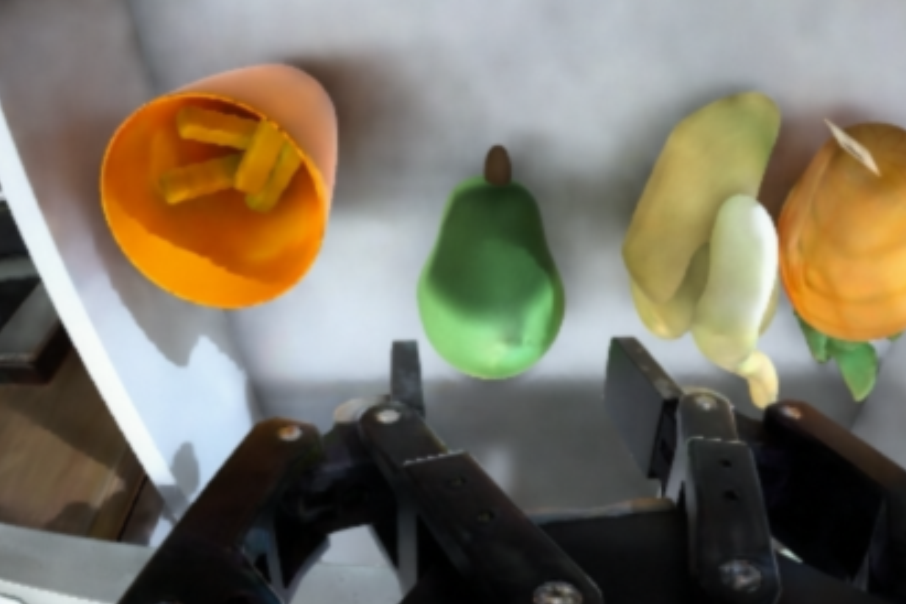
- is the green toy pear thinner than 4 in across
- Yes.
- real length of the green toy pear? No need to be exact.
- 3 in.
